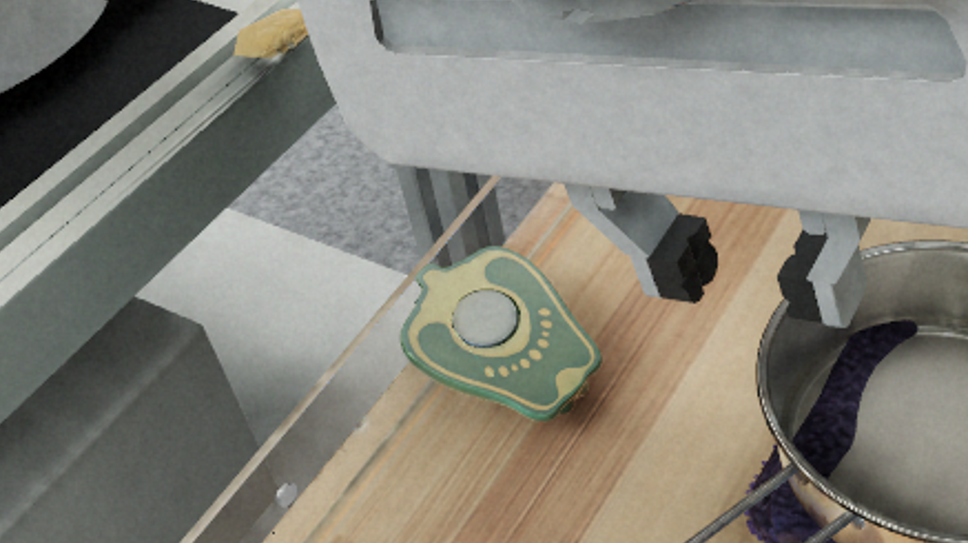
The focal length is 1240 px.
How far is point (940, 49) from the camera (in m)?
0.23
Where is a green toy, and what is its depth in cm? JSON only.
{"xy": [466, 320], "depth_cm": 35.4}
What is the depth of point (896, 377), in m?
0.34
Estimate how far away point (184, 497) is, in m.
0.65
